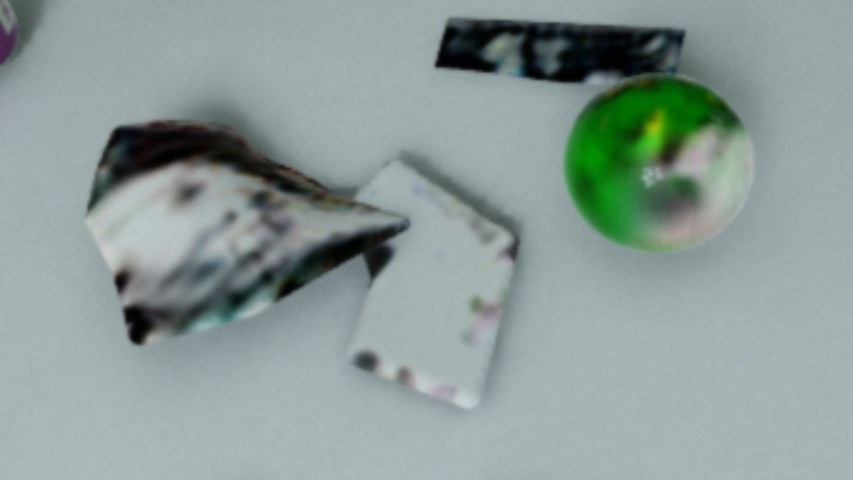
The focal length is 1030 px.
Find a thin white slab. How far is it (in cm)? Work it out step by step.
Location: (411, 308)
Endpoints: (367, 266), (504, 301)
Span in pixels = √((504 - 367)² + (301 - 266)²) = 141 px
True span ≈ 5.3 cm
Depth = focal length · true span / span in pixels = 1030 · 5.3 / 141 = 38.7 cm
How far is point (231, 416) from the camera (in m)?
0.353
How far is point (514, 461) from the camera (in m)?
0.328
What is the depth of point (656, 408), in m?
0.333
